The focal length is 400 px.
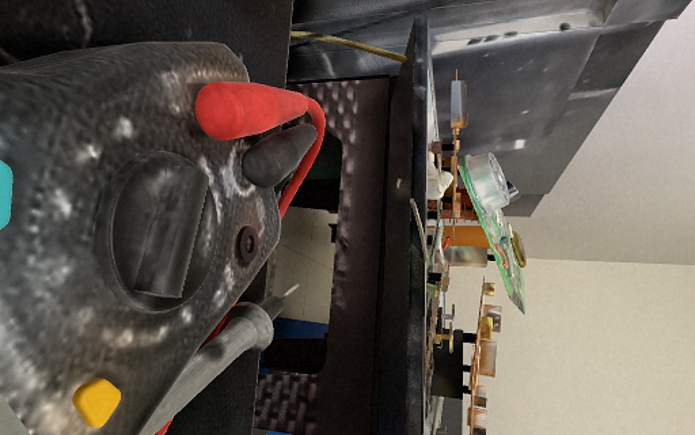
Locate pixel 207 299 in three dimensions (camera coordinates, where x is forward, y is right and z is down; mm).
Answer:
(86, -30, 18)

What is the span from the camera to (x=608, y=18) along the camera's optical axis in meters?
0.477

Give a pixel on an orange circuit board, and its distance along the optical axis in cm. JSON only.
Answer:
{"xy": [483, 358], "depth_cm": 48.3}

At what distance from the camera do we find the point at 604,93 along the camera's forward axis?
65.4cm

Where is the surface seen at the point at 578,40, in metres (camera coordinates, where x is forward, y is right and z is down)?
(0.512, 0.298, -0.228)

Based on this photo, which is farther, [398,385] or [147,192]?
[398,385]

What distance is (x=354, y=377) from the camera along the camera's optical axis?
1.585ft

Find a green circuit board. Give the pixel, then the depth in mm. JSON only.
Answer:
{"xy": [509, 272], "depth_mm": 521}

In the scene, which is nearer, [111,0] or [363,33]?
[111,0]

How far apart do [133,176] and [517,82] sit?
0.648 metres

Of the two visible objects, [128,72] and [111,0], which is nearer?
[128,72]

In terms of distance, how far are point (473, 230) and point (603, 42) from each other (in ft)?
1.056

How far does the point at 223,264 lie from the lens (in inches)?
3.60

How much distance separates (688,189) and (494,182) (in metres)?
1.142

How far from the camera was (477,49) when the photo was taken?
54.6 centimetres

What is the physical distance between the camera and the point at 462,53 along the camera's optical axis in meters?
0.556

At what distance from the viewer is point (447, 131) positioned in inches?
30.24

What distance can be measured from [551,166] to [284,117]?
3.225ft

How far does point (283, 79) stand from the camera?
0.187 metres
